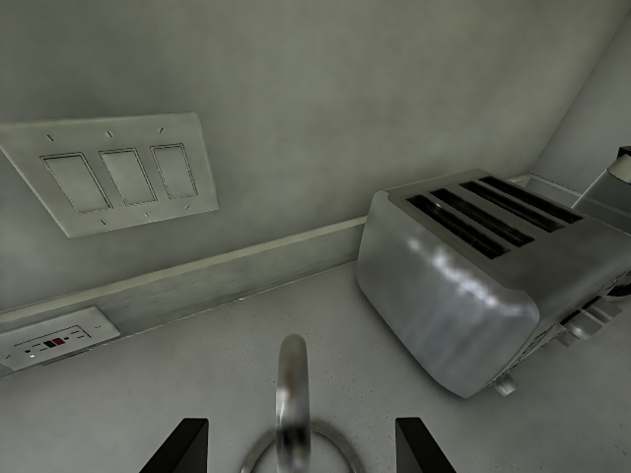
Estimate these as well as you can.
Q1. Relative to the camera, is the point at column 436, row 157 nearer than the metal paper towel holder at column 291, row 350? Answer yes or no.
A1. no

Q2. Report the depth value at the silver toaster at column 459, row 269. I need it in inches.
A2. The photo places the silver toaster at column 459, row 269 at a depth of 10.7 inches.

Q3. Is the point at column 525, row 190 at less than 38 inches from the camera? Answer yes or no.
A3. yes

